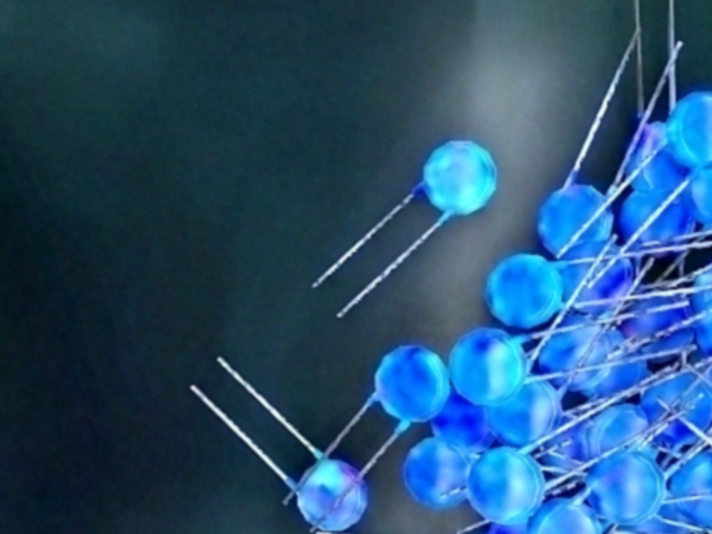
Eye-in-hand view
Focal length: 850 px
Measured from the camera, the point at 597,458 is 13.5 cm away.
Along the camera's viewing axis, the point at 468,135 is 15.7 cm out.
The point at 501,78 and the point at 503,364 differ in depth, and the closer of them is the point at 503,364.
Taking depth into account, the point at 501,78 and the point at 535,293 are 4.1 cm apart.
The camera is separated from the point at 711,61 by 15.4 cm.
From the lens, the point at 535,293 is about 14.1 cm away.
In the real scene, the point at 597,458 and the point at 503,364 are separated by 2.2 cm, point to point.
